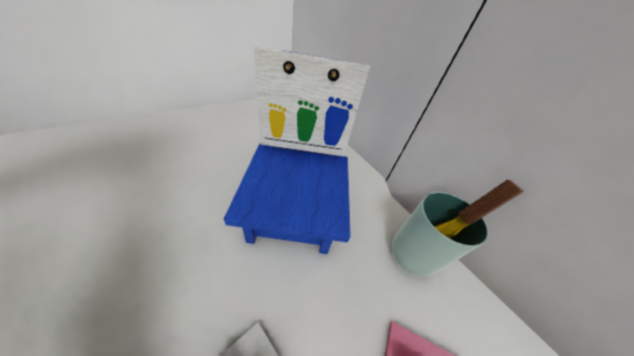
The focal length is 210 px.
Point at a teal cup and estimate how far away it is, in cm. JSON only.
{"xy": [418, 246], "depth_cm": 24.2}
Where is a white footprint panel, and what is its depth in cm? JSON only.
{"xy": [294, 107], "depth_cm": 26.9}
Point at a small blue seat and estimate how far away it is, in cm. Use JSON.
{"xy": [281, 175], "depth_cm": 29.8}
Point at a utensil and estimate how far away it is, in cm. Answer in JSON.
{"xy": [466, 218], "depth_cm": 23.8}
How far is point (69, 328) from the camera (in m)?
0.205
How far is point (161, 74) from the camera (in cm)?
44.4
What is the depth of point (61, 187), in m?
0.311
